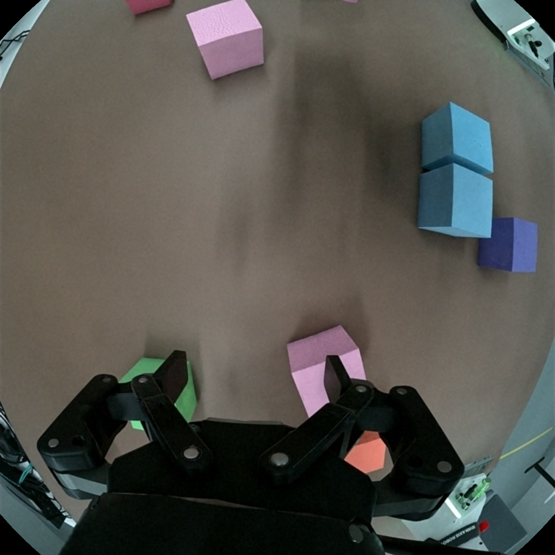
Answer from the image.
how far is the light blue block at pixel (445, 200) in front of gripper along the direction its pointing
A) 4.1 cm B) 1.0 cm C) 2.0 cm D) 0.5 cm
A

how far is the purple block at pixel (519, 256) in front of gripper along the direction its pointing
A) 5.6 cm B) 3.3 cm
B

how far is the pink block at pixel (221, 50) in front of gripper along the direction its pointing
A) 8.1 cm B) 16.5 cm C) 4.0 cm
C

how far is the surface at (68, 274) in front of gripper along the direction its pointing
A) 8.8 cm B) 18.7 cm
A

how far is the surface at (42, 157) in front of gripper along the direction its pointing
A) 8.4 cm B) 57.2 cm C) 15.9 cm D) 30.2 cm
A

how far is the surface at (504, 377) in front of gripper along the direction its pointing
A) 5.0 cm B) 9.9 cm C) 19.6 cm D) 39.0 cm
B

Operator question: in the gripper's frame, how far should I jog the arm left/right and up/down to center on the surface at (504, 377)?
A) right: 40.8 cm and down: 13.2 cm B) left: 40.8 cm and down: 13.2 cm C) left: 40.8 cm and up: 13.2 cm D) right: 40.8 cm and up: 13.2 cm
A

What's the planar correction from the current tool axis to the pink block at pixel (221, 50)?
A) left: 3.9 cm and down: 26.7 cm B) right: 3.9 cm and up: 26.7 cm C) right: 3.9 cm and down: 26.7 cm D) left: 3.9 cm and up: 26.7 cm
D

